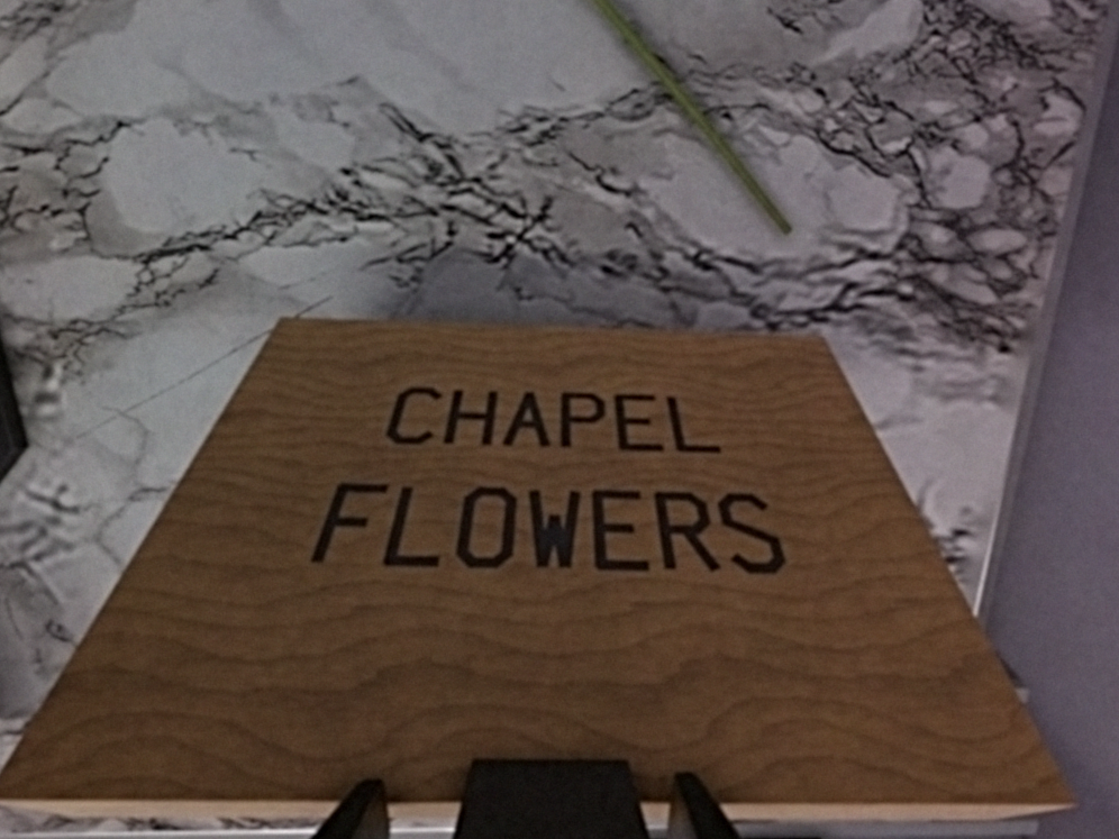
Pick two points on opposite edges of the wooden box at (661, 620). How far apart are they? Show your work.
Real size ≈ 19.9 cm
Endpoints: (105, 600), (983, 632)
Size in pixels = sqrt((983 - 105)^2 + (632 - 600)^2) = 879 px
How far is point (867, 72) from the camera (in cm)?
21.2
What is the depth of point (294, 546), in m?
0.123
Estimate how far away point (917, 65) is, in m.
0.211
